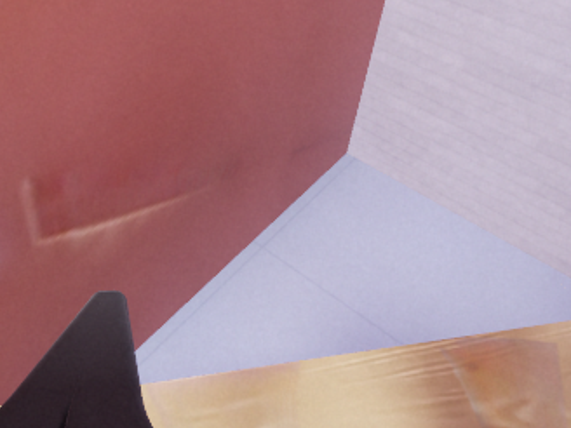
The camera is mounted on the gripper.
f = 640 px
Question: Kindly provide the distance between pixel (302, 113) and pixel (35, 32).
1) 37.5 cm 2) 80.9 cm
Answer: 2

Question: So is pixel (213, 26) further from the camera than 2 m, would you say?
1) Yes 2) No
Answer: 2

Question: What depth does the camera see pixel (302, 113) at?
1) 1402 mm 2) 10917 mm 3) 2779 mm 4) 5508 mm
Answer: 1

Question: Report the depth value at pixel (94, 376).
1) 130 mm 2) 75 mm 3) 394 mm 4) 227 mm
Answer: 2

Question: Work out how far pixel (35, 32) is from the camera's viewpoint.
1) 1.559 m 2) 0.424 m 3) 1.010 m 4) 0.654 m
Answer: 4

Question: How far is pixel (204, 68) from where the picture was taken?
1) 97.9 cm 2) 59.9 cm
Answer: 1

